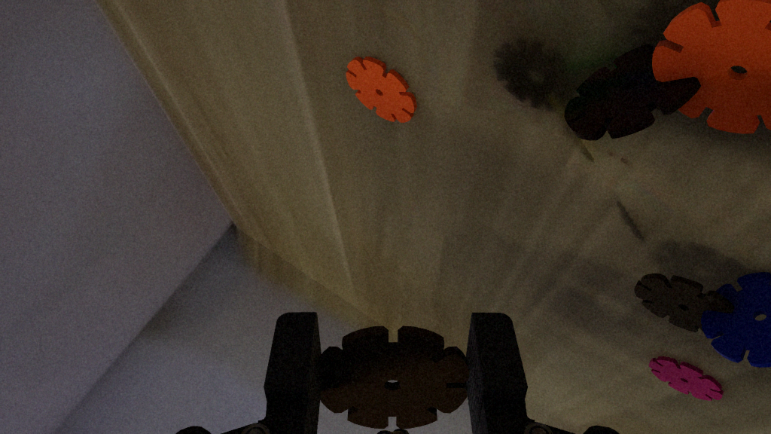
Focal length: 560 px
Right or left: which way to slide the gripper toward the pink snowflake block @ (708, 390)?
Right.
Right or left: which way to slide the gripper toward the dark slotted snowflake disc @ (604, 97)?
Right.
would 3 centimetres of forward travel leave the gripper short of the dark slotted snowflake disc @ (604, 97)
Yes.
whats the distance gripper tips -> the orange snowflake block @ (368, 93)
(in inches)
5.4 inches.
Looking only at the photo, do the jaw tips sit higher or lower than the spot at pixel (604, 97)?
Lower.
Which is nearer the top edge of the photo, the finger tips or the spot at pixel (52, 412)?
The finger tips.
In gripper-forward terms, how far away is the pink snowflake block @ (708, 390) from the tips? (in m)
0.085 metres.
